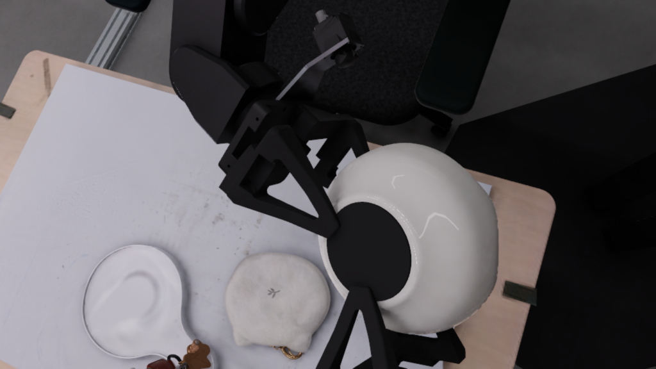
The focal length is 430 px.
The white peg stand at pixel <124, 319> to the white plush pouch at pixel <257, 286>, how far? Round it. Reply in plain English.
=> The distance separating the white peg stand at pixel <124, 319> and the white plush pouch at pixel <257, 286> is roughly 22 cm.
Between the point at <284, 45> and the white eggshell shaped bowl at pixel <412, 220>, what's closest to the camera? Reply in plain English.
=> Between the white eggshell shaped bowl at pixel <412, 220> and the point at <284, 45>, the nearer to the camera turns out to be the white eggshell shaped bowl at pixel <412, 220>.
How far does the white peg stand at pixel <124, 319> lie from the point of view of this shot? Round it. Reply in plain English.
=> Relative to the camera, the white peg stand at pixel <124, 319> sits at a depth of 65 cm.
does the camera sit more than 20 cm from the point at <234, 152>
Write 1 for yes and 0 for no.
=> 1
